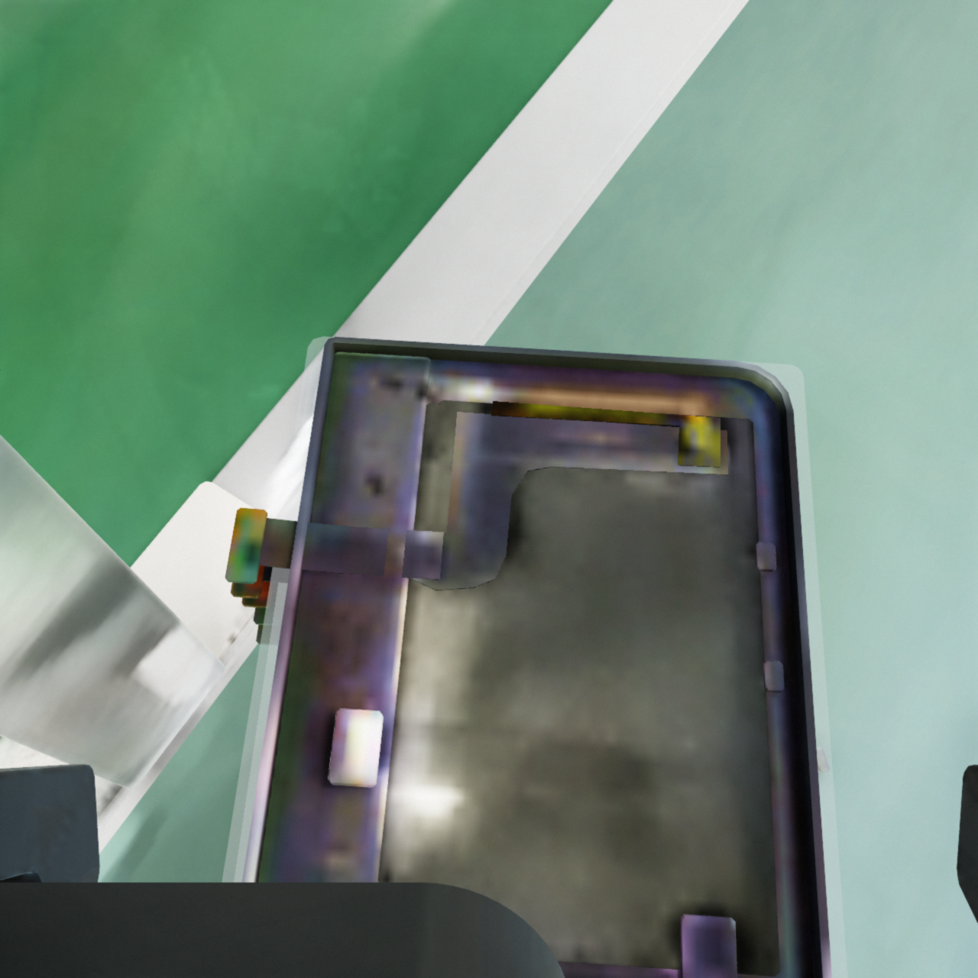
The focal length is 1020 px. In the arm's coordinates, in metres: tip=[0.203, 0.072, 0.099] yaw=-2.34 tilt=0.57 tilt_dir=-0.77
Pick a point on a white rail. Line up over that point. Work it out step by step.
White rail: at (623, 76)
Going straight down, the gripper lands at: (517, 859)
Offset right in the picture ≈ 0.052 m
Offset up in the picture ≈ 0.326 m
Picture right, in the arm's axes = (cos(yaw), sin(yaw)) = (cos(-2.34), sin(-2.34)) = (-0.696, -0.718)
Picture up, in the arm's axes = (-sin(yaw), cos(yaw)) = (0.718, -0.696)
Move = offset right * picture right + offset up * picture up = 0.052 * (-0.696, -0.718) + 0.326 * (0.718, -0.696) = (0.198, -0.264) m
Target = tip + move = (0.203, 0.072) + (0.198, -0.264) = (0.401, -0.192) m
Distance to move = sqrt(0.198^2 + (-0.264)^2) = 0.330 m
Lined up before the move (within 0.02 m)? 0.330 >= 0.02, so no
